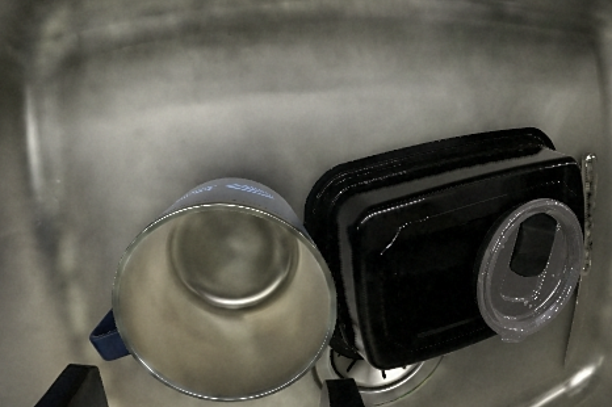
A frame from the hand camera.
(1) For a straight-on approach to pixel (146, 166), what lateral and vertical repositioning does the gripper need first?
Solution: Left: 6.2 cm, then up: 4.6 cm.
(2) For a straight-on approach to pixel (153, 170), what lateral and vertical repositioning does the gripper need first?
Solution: Left: 5.7 cm, then up: 4.4 cm.
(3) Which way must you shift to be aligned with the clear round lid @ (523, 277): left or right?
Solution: Right.
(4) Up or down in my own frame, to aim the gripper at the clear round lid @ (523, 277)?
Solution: Down.
